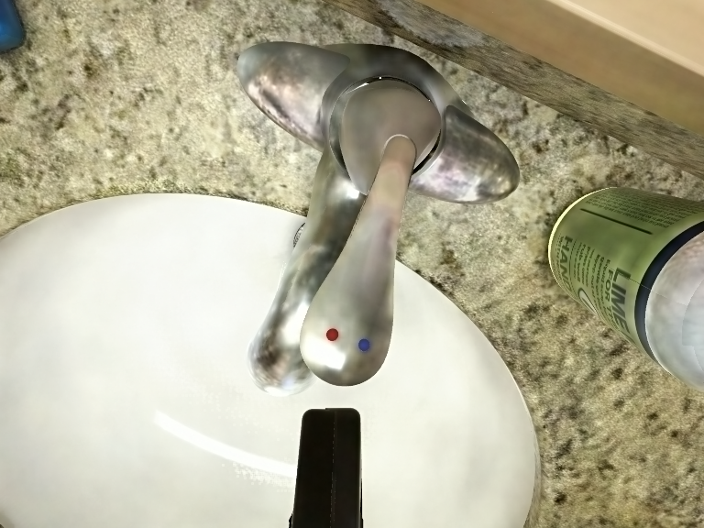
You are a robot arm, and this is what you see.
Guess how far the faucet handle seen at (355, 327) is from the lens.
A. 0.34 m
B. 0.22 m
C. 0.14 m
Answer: C
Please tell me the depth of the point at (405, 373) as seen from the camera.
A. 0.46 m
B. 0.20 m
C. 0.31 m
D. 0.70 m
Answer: A
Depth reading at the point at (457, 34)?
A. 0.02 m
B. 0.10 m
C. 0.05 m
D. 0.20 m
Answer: D
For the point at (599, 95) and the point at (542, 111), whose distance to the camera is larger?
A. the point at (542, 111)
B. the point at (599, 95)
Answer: A
